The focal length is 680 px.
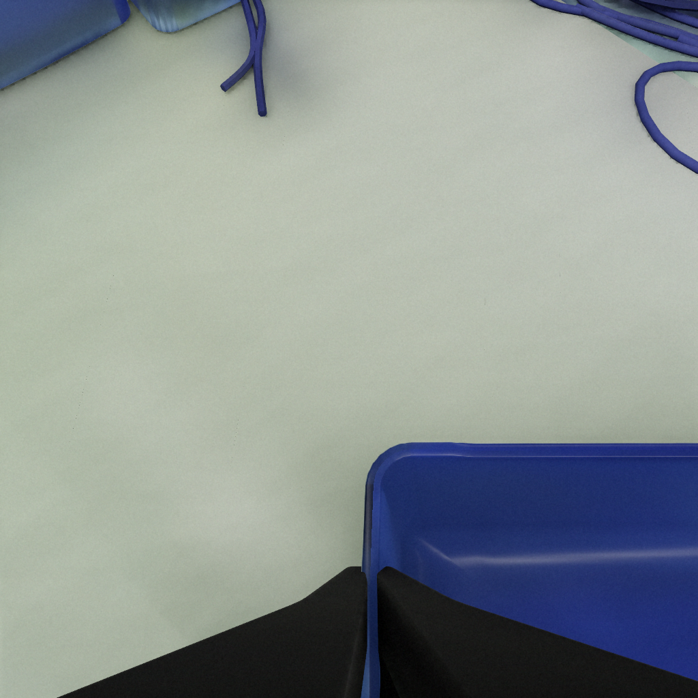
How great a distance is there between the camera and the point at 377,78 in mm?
240

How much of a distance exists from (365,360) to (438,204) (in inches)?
2.35

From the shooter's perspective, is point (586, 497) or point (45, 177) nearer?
point (586, 497)

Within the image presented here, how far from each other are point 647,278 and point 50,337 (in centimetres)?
18.0

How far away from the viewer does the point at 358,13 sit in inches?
9.98

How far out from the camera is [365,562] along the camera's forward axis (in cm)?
10.1

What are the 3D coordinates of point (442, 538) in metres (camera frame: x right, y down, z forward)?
(0.018, 0.037, 0.132)

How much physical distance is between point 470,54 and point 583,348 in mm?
118

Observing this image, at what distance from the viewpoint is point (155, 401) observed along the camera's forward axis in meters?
0.193

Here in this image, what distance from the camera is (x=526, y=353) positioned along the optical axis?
19.8cm

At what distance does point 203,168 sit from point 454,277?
9.1 centimetres

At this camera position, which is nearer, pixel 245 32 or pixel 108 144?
pixel 108 144

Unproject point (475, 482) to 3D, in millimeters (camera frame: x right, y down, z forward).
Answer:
(21, 23, 116)

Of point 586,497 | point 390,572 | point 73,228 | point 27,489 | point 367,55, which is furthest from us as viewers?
point 367,55

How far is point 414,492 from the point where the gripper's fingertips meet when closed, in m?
0.020

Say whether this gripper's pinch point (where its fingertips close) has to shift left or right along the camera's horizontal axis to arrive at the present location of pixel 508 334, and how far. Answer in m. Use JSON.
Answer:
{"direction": "right", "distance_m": 0.044}

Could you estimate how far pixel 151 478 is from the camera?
184mm

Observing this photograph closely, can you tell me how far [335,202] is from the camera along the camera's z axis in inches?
8.64

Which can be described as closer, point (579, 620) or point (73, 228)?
point (579, 620)

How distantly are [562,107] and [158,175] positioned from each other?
5.49 inches

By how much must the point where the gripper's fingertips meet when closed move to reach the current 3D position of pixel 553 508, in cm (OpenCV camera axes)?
(3.4, -1.2, 1.3)

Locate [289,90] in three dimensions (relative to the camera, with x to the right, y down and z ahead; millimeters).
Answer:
(-21, -91, 239)

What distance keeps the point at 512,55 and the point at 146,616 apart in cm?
21.7

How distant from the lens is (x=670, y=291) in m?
0.206

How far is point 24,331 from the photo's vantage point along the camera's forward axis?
0.662 ft

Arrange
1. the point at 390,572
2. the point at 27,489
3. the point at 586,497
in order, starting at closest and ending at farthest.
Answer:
the point at 390,572 < the point at 586,497 < the point at 27,489

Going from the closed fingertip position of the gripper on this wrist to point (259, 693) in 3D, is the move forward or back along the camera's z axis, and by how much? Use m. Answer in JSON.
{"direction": "back", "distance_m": 0.068}
